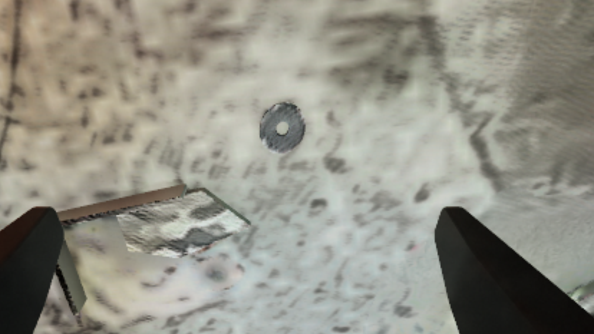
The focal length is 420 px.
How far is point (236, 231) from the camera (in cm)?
20.3
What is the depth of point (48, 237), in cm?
9.2
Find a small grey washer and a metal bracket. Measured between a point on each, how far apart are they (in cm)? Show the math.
Small grey washer: pixel (289, 139), depth ≈ 18.7 cm
Metal bracket: pixel (201, 212), depth ≈ 19.9 cm
Difference across the image ≈ 5.4 cm
Depth difference = 19.9 - 18.7 = 1.2 cm
Straight-line distance = √(difference across the image² + depth difference²) = √(5.4² + 1.2²) = 5.5 cm
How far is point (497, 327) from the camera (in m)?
0.075
